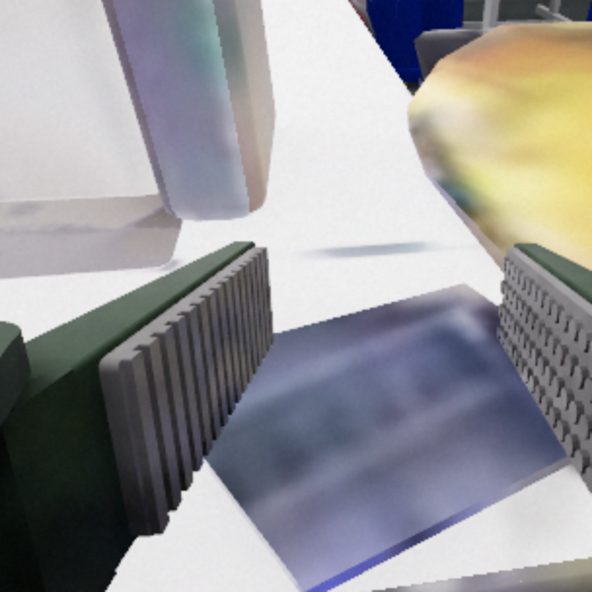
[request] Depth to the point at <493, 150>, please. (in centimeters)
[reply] 25.8 centimeters
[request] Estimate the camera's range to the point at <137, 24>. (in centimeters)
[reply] 19.2 centimeters
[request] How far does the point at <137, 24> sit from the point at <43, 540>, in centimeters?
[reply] 18.1 centimeters
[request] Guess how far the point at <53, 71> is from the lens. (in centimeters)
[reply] 23.2 centimeters
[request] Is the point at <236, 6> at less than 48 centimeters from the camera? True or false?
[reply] true
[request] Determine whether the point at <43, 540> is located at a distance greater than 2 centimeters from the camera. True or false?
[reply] true
